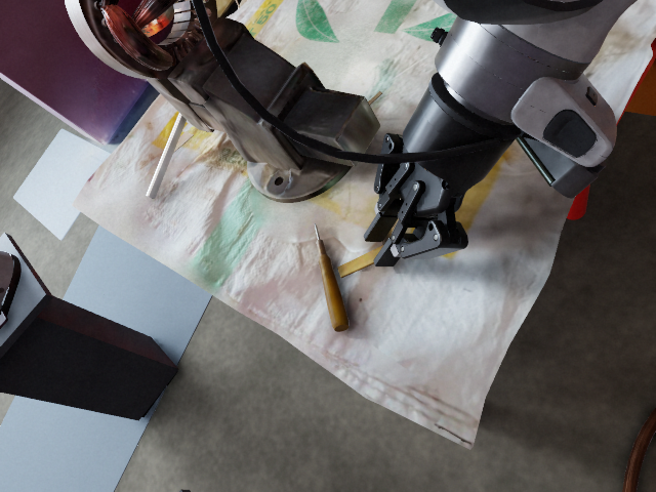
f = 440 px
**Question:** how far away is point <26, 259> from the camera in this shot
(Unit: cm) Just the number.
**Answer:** 71.4

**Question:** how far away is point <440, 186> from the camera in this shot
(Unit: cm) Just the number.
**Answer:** 34.5

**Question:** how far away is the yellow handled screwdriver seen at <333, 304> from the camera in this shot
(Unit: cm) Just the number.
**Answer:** 42.8

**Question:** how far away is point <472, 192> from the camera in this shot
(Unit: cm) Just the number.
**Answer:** 44.4

